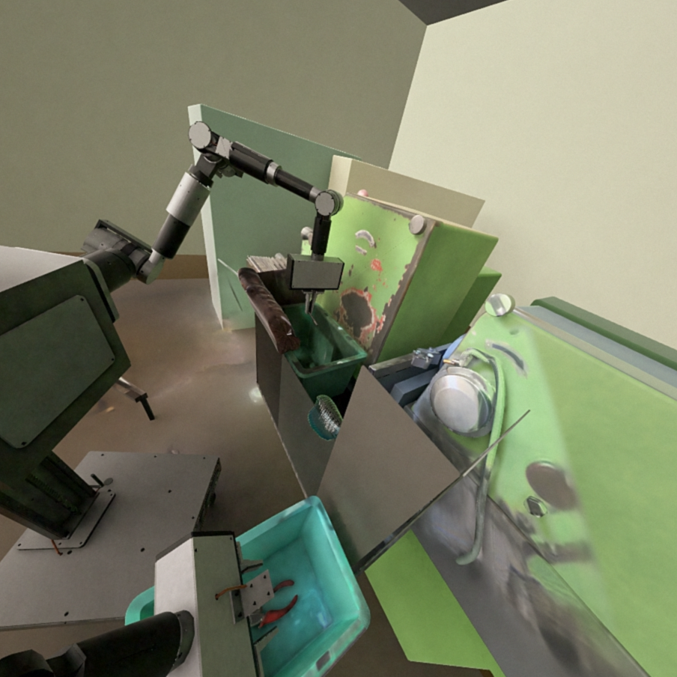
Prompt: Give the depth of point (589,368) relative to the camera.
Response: 0.346 m

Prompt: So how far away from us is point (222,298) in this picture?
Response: 2.207 m

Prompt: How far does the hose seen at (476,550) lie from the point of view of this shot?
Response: 0.486 m

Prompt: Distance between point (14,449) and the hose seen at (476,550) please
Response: 0.880 m

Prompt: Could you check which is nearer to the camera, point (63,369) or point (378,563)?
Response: point (63,369)

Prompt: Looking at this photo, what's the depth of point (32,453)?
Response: 0.393 m

